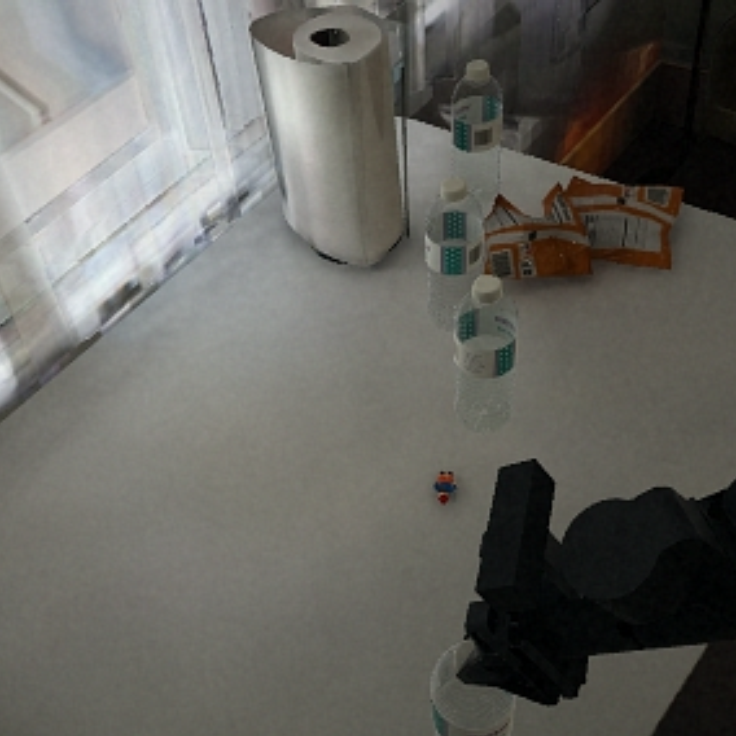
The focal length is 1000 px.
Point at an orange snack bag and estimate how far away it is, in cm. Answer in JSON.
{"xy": [522, 252], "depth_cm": 121.7}
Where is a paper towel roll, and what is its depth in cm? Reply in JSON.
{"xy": [345, 130], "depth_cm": 114.6}
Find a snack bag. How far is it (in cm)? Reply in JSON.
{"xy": [633, 221], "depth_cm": 124.6}
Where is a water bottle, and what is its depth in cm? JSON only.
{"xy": [496, 335], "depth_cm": 98.3}
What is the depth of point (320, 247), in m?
1.322
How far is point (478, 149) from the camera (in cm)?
126.4
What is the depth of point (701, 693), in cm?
169.7
